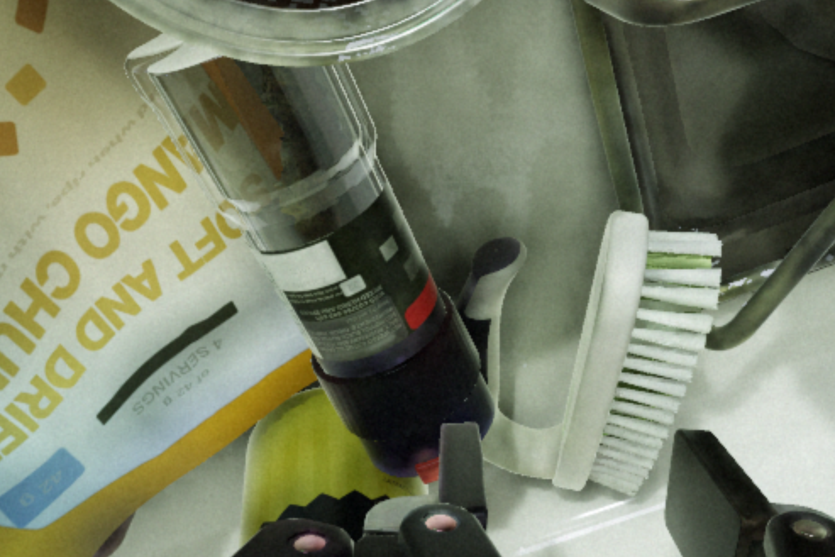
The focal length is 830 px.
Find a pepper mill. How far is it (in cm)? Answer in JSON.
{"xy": [314, 224], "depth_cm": 17.9}
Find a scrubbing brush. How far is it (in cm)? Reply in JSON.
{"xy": [637, 261], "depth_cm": 20.7}
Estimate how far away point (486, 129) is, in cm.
21.8
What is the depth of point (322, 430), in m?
0.24
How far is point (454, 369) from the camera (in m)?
0.21
